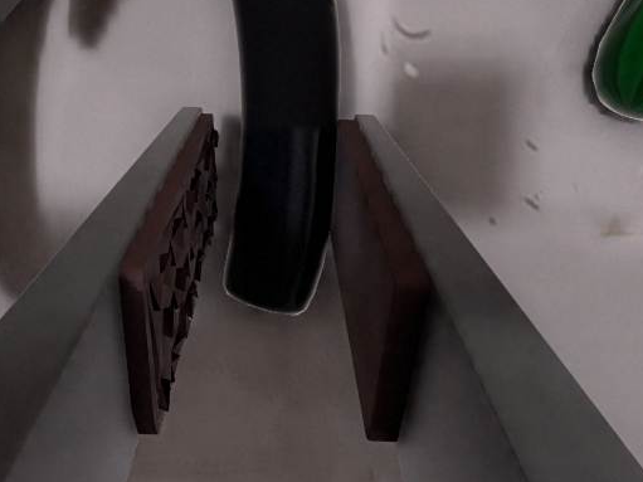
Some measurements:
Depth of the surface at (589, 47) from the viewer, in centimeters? 12.0 centimeters
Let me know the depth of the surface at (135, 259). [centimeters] 4.5 centimeters
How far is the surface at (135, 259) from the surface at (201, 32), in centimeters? 8.1 centimeters
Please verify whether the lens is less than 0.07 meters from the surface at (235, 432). No
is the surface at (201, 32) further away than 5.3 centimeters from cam Yes
